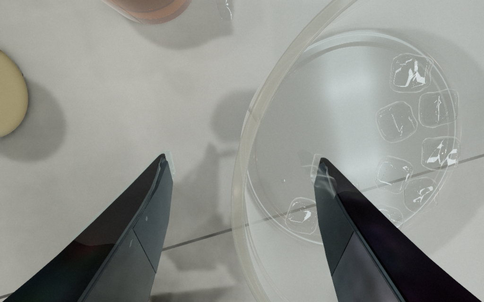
how far the point at (8, 78) from gripper fingers
12.5 cm.
Should the jaws be shifted right to match up with the point at (41, 164)?
No.
Are the gripper fingertips closer than 10 cm to the point at (223, 172)?
Yes.
Let me know the depth of the point at (41, 164).
15.1 cm.
